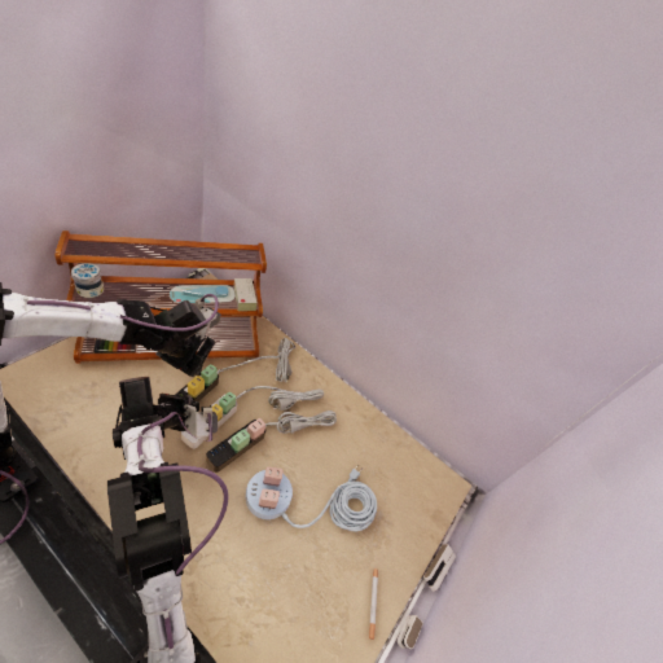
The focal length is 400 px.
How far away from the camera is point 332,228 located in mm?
1026

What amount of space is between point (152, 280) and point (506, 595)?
1.096 metres

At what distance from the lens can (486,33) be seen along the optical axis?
64.0 centimetres

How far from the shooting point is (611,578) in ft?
1.490

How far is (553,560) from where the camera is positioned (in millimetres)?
589

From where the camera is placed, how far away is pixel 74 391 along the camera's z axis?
1.040 meters

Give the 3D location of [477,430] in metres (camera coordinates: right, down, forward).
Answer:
(0.379, 0.258, 1.049)

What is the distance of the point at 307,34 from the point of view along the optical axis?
2.698ft

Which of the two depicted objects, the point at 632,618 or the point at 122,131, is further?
the point at 122,131

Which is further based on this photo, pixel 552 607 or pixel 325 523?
pixel 325 523

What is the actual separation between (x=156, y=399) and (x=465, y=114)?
97.6 cm

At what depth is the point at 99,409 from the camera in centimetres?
102.3

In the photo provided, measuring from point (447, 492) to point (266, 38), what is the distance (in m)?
1.193

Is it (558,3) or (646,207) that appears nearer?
(558,3)

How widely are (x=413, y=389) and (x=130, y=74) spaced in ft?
3.369

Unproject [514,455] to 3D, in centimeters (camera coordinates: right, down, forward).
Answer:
(46.0, 31.0, 101.2)

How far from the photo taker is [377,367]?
3.834 feet
